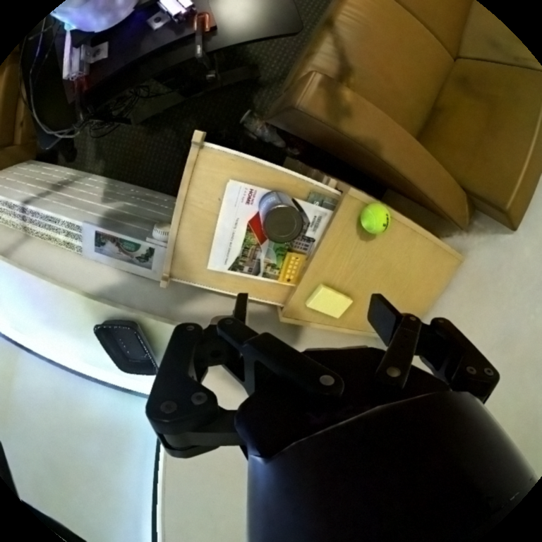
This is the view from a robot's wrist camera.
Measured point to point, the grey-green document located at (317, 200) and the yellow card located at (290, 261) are 16.3 centimetres apart.
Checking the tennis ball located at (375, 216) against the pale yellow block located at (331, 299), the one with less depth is the tennis ball.
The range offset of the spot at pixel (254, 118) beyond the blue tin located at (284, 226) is 53.5 centimetres.
